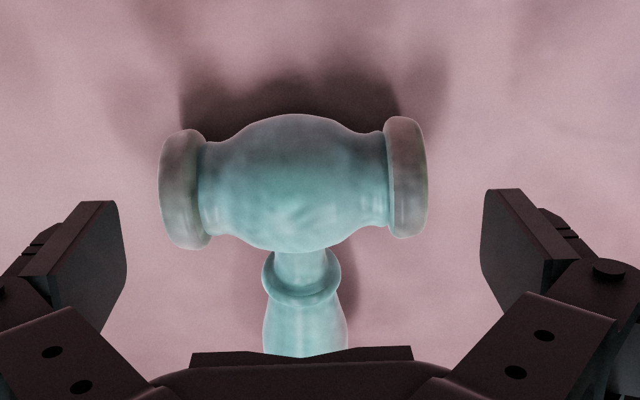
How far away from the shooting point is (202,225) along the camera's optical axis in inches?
6.47

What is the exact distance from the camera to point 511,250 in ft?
0.412

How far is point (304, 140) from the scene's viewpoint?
15.5cm

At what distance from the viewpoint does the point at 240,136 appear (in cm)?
16.2

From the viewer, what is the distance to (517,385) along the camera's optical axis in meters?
0.069

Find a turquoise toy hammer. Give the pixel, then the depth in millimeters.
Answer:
(272, 178), 152 millimeters

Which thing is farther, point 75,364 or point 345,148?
point 345,148

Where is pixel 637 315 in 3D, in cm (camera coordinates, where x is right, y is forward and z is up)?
(5.0, 9.6, -1.8)

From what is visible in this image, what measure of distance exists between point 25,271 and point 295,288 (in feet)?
0.310

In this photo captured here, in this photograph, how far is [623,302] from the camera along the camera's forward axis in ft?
0.306

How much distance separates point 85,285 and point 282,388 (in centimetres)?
5.9

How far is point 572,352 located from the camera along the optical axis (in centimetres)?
7.4

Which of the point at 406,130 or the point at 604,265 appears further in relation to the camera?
the point at 406,130

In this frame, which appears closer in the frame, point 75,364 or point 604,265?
point 75,364

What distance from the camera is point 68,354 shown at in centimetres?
7.6

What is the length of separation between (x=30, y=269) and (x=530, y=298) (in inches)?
3.29

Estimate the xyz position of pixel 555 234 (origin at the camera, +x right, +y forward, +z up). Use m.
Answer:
(0.045, 0.117, -0.007)
